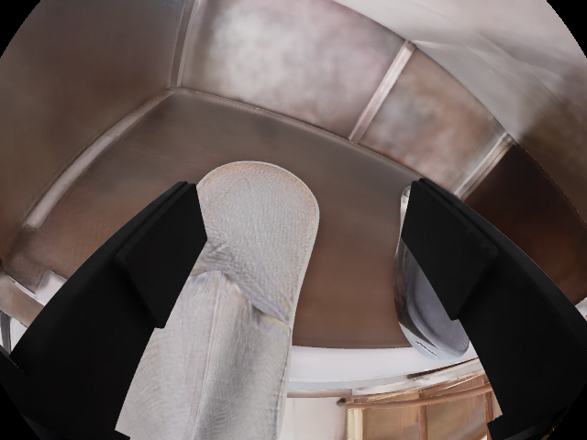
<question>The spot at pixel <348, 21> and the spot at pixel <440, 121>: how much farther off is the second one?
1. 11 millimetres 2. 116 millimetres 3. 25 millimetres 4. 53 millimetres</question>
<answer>2</answer>
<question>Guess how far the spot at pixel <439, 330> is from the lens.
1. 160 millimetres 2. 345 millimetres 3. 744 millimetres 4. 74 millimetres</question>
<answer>1</answer>
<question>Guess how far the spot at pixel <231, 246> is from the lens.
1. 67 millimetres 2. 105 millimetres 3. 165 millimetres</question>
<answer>3</answer>
